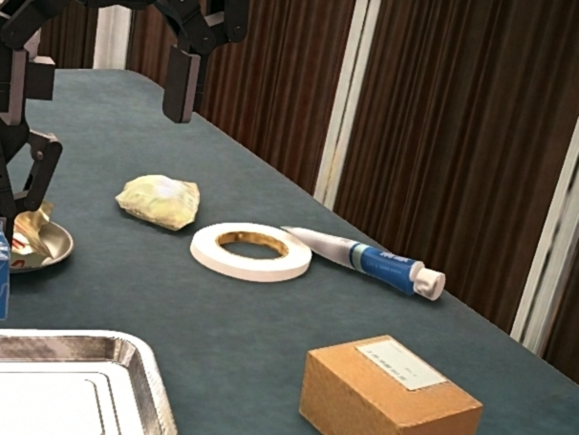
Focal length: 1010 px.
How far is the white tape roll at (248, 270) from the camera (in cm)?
106.9
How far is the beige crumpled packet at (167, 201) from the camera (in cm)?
120.7
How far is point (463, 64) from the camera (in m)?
1.14
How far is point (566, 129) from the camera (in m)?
1.02
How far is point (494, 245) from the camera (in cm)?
112.4
